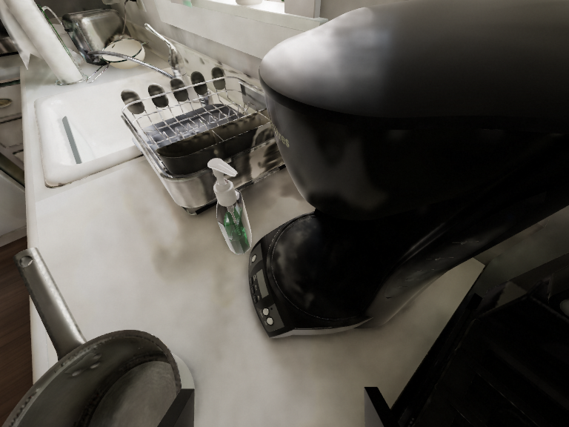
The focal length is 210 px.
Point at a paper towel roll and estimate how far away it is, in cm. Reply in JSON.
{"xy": [36, 39], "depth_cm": 79.9}
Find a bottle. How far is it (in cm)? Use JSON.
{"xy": [227, 216], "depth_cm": 30.1}
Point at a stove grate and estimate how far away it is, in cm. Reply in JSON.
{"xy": [452, 379], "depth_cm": 23.7}
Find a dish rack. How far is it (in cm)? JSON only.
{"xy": [199, 190], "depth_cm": 35.4}
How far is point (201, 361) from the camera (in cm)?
27.7
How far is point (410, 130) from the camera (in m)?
0.079
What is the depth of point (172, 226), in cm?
41.7
